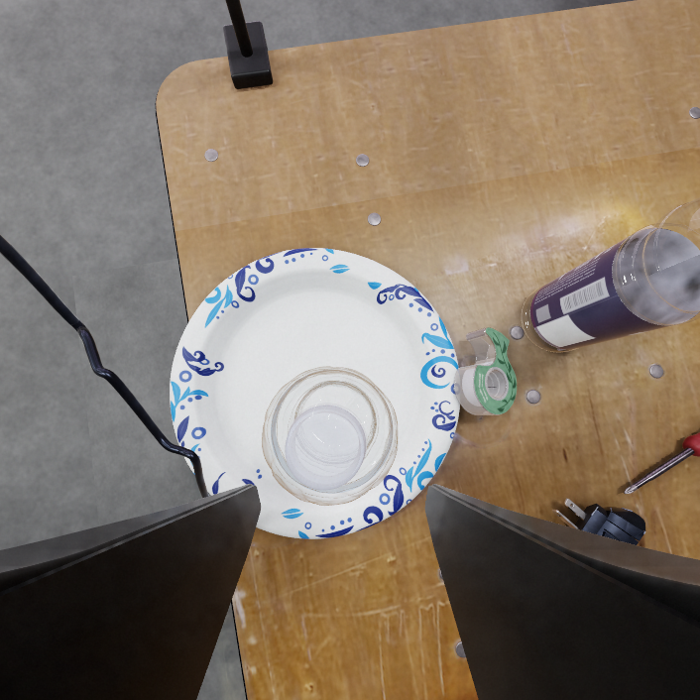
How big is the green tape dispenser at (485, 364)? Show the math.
Actual span: about 7.5 cm
Edges: (485, 327), (485, 415)
Apparent span = 415 - 327 = 88 px
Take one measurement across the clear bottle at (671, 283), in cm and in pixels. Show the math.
Actual span: about 6.5 cm
Edges: (648, 225), (687, 323)
Apparent span = sqrt((687 - 648)^2 + (323 - 225)^2) = 105 px
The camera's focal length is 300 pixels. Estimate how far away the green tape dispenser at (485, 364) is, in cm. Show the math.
Distance from the camera = focal length * actual span / apparent span = 300 * 7.5 / 88 = 25.6 cm
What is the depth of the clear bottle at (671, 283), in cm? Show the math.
Distance from the camera = focal length * actual span / apparent span = 300 * 6.5 / 105 = 18.6 cm
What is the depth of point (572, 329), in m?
0.24
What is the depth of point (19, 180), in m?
1.07
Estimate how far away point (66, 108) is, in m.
1.10
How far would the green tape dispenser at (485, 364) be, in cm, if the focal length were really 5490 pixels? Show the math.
Distance from the camera = focal length * actual span / apparent span = 5490 * 7.5 / 88 = 467.9 cm
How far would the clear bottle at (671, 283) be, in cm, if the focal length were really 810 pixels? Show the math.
Distance from the camera = focal length * actual span / apparent span = 810 * 6.5 / 105 = 50.1 cm
